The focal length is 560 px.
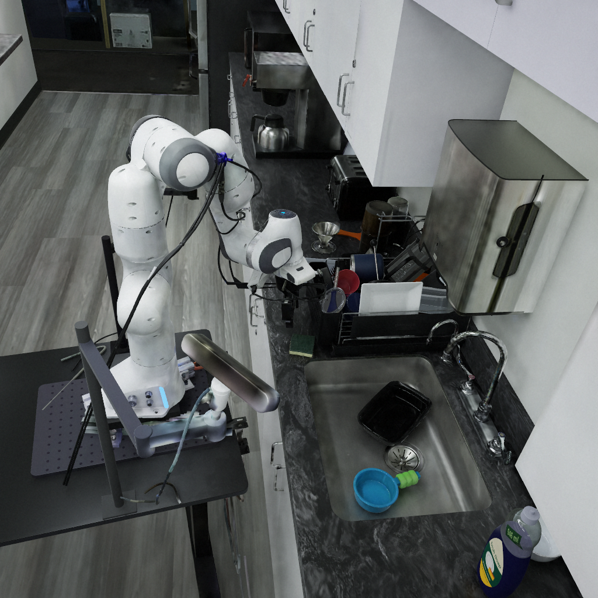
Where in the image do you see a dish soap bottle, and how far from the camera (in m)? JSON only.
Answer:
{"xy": [505, 571], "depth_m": 1.073}

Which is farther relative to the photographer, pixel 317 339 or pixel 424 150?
pixel 317 339

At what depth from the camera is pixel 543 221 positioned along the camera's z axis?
1.224m

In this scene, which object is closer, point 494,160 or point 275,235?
point 494,160

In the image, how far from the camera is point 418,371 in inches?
69.78

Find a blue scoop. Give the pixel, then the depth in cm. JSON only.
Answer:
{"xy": [375, 483], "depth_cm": 151.8}

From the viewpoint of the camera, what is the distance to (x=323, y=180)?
2645 millimetres

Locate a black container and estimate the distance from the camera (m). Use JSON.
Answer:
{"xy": [410, 407], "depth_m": 1.734}

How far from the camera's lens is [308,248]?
2.163 m

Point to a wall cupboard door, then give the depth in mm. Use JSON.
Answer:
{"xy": [318, 36], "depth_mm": 2306}

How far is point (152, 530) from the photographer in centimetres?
212.4

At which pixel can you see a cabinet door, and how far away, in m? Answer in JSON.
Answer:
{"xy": [364, 115], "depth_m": 1.662}

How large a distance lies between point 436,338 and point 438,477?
0.435 m

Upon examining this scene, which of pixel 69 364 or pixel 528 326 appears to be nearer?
pixel 528 326

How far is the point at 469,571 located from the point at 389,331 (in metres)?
0.678

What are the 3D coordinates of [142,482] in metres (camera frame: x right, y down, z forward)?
(-0.378, 0.442, 1.349)

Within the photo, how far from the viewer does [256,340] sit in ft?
7.820

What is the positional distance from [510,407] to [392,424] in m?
0.359

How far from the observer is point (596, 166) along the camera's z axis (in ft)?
3.768

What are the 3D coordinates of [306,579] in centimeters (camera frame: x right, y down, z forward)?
(1.6, 57.8, 115.5)

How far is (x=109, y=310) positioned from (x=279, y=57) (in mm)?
1617

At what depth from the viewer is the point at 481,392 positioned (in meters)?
1.616

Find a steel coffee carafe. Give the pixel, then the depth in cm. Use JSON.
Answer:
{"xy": [270, 134], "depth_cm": 275.9}
